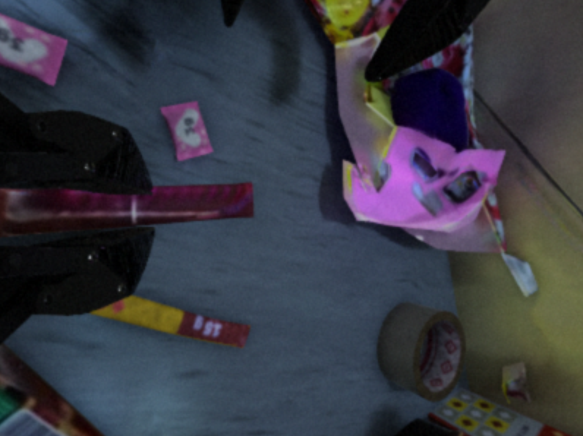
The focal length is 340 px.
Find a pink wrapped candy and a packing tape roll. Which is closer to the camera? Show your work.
Pink wrapped candy: pixel (5, 41), depth ≈ 19.4 cm
Packing tape roll: pixel (399, 346), depth ≈ 34.6 cm
Comparison: 19.4 < 34.6
Answer: pink wrapped candy
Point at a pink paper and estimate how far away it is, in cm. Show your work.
Location: (409, 195)
Edges: (412, 228), (427, 136)
Size in the image = sqrt((427 - 412)^2 + (228 - 136)^2) = 93 px
True size ≈ 8.9 cm
Distance = focal length * true size / size in the image = 340 * 8.9 / 93 = 32.5 cm
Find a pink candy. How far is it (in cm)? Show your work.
Location: (192, 123)
Edges: (178, 104), (195, 156)
Size in the image = sqrt((195 - 178)^2 + (156 - 104)^2) = 55 px
True size ≈ 4.0 cm
Distance = focal length * true size / size in the image = 340 * 4.0 / 55 = 24.7 cm
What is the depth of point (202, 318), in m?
0.258
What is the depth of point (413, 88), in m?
0.316
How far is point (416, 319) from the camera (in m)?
0.350
